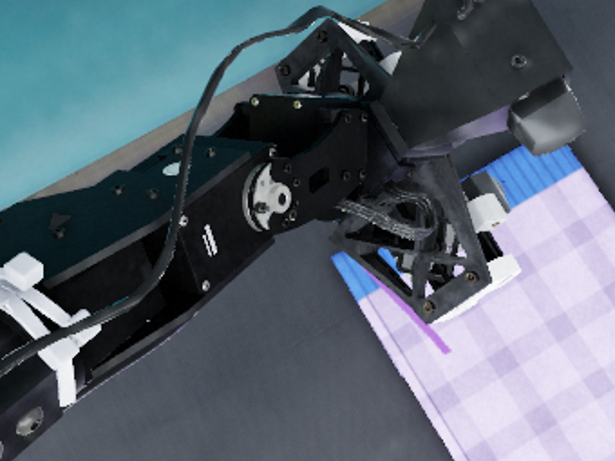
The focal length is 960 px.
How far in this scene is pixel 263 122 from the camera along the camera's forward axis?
1.329ft

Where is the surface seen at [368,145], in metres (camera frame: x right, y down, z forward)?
(0.027, -0.037, 0.420)

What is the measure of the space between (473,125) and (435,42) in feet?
0.118

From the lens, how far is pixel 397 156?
0.415 metres

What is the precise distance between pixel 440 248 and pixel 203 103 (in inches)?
7.52

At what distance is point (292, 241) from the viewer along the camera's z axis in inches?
23.55

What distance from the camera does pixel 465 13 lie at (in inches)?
14.69

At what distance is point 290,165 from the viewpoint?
0.364m

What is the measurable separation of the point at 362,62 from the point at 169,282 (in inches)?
6.46

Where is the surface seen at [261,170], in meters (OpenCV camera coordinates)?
(-0.016, -0.022, 0.358)

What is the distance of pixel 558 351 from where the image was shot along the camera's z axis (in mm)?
541

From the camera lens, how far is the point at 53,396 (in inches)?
11.69

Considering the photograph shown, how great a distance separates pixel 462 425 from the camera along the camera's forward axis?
53.6cm

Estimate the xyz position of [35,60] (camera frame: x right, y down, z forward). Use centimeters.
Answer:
(-15.0, -9.4, 56.6)

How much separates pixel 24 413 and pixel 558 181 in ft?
1.245

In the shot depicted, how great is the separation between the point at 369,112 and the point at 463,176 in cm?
18.9

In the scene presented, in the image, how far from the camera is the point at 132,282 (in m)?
0.329
